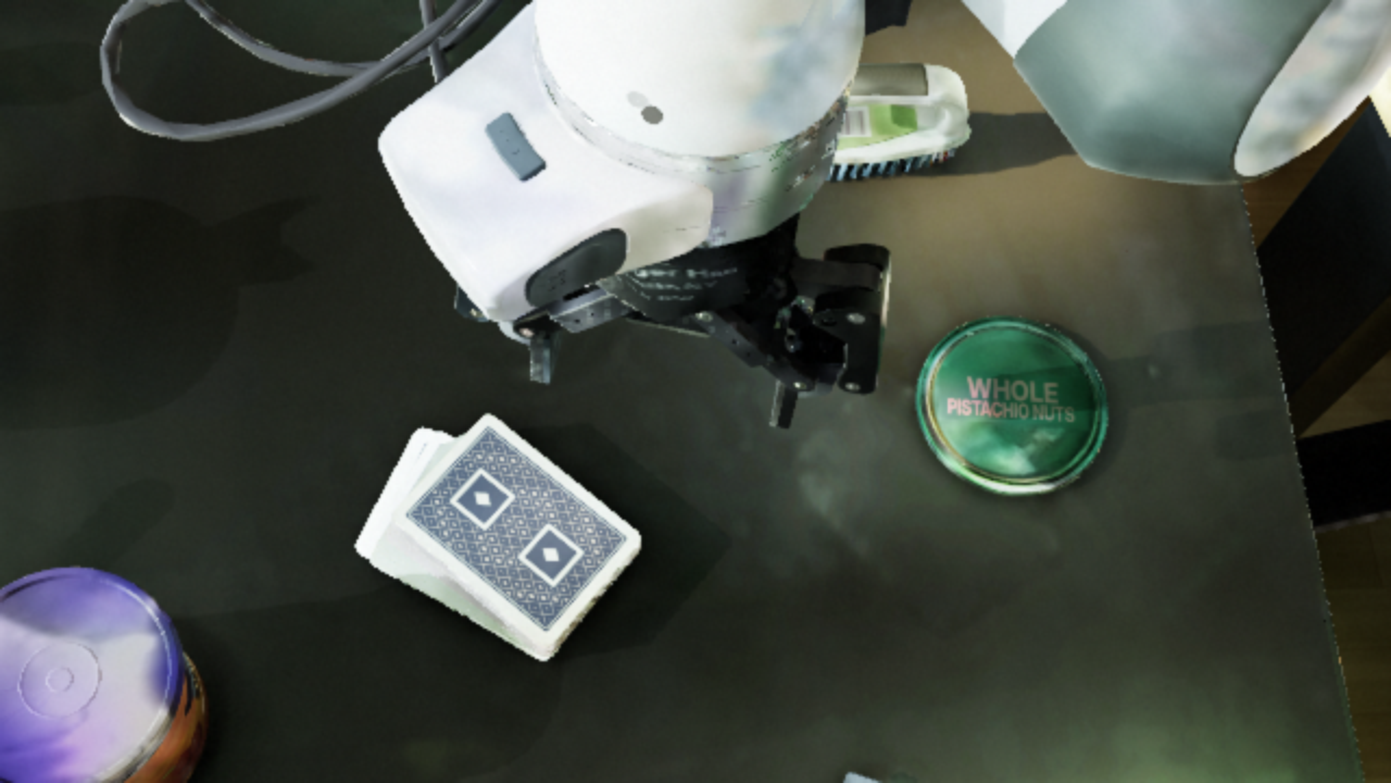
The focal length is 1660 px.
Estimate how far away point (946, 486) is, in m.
0.744
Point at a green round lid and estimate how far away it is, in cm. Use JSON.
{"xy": [1009, 390], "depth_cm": 76.0}
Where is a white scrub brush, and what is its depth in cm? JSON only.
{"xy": [879, 103], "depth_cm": 75.4}
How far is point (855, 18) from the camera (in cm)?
42.9
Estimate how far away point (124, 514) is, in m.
0.712
